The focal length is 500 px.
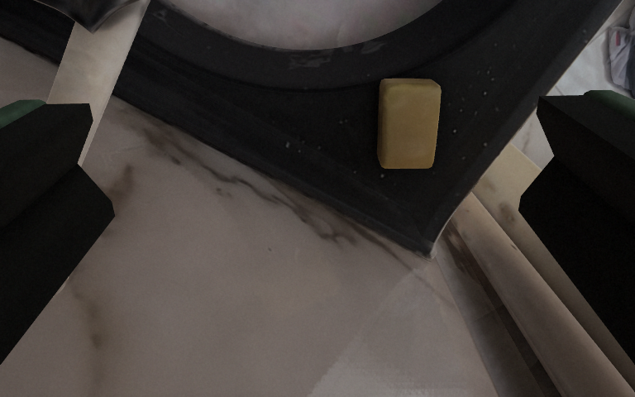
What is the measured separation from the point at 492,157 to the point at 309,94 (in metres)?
0.17

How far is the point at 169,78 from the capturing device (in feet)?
1.35

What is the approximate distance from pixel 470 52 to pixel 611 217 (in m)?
0.38

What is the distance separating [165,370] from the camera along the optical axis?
19.5cm

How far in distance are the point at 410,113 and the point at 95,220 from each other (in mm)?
343

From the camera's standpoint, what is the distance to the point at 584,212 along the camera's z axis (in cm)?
7.3

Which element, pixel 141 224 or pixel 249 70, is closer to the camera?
pixel 141 224

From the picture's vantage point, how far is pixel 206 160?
0.37 m

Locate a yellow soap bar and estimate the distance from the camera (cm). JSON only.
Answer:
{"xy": [416, 103], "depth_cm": 39.7}

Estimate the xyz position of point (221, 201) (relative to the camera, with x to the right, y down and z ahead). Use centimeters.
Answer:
(-6.5, 0.2, 33.3)

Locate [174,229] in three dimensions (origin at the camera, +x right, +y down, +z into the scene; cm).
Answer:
(-8.0, 1.7, 27.7)

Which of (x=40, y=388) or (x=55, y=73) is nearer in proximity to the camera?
(x=40, y=388)

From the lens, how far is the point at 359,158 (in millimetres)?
449

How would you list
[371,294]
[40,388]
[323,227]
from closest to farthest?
1. [40,388]
2. [371,294]
3. [323,227]

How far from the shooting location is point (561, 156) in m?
0.08

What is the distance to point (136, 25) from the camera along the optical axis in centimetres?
15.2

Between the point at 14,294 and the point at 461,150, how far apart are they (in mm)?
420

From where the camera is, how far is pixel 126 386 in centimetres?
18.0

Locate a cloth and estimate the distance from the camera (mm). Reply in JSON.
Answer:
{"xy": [621, 44], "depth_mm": 1207}
